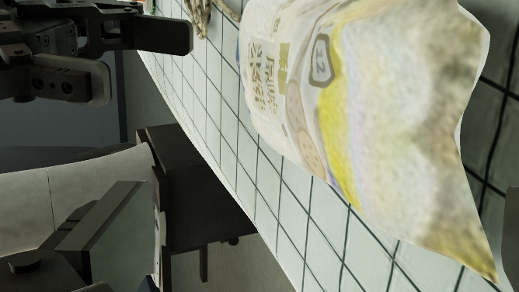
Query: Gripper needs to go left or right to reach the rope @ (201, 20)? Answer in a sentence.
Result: It's left for the rope @ (201, 20).
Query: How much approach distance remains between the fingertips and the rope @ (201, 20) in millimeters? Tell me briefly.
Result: Looks like 392 mm.
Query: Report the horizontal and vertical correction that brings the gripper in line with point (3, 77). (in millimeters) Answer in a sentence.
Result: Move 156 mm left and 3 mm up.
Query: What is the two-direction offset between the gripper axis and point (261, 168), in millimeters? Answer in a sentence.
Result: Move the gripper 58 mm left and 107 mm down.
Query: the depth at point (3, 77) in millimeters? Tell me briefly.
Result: Roughly 290 mm from the viewpoint.
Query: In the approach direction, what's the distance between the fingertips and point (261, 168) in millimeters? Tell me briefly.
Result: Estimated 304 mm.
